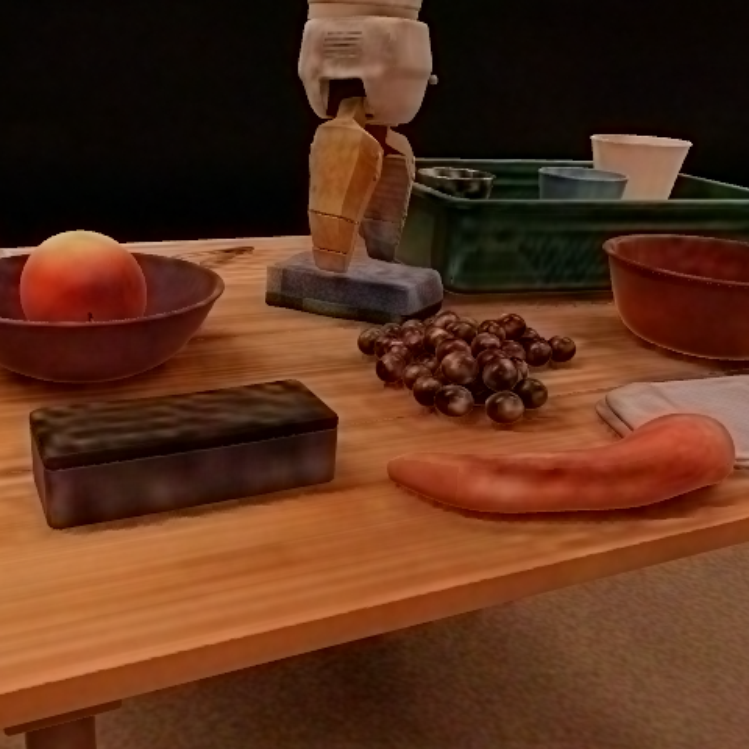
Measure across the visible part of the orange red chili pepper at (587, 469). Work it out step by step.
Actual span ≈ 14.3 cm
Edges: (423, 494), (734, 447)
Span in pixels = sqrt((734 - 423)^2 + (494 - 447)^2) = 315 px
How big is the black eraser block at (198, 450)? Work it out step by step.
Actual span ≈ 12.7 cm
Edges: (32, 470), (336, 435)
Span in pixels = sqrt((336 - 32)^2 + (470 - 435)^2) = 306 px
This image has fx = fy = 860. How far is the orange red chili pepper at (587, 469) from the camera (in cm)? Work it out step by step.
Depth = focal length * actual span / span in pixels = 860 * 14.3 / 315 = 39.0 cm
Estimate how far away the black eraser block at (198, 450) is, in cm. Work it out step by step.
Depth = focal length * actual span / span in pixels = 860 * 12.7 / 306 = 35.7 cm
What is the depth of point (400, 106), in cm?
57.6
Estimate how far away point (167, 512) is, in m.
0.358
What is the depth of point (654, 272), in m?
0.547
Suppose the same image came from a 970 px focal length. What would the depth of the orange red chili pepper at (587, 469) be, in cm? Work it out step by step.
Depth = focal length * actual span / span in pixels = 970 * 14.3 / 315 = 44.0 cm
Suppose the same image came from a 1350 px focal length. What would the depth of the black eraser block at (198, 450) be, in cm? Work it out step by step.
Depth = focal length * actual span / span in pixels = 1350 * 12.7 / 306 = 56.0 cm
